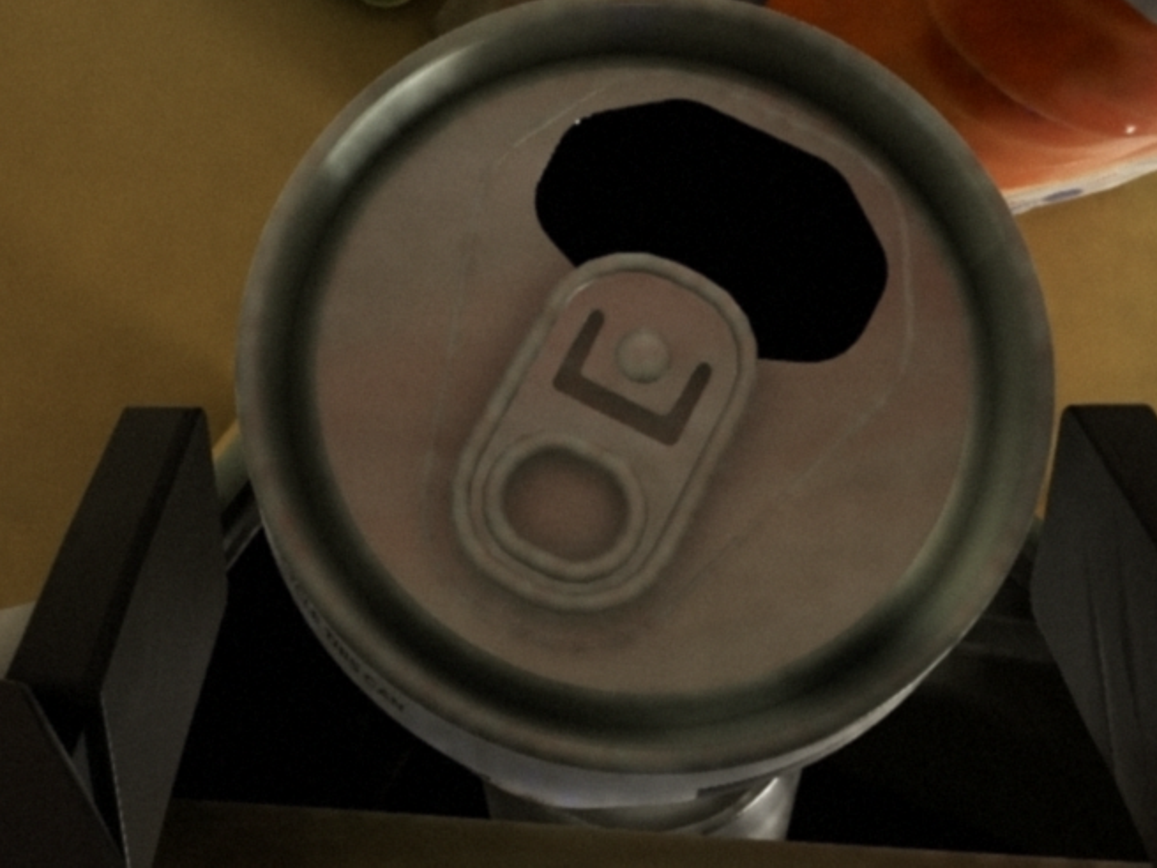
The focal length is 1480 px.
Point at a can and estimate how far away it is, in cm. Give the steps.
Location: (682, 296)
Edge pixels: (351, 677), (927, 101)
Size in pixels = √((927 − 351)² + (677 − 101)²) = 815 px
Actual size ≈ 5.5 cm
Distance = focal length × actual size ÷ size in pixels = 1480 × 5.5 ÷ 815 = 10.0 cm
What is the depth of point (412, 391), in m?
0.100
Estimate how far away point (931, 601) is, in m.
0.097
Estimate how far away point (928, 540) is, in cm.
9.7
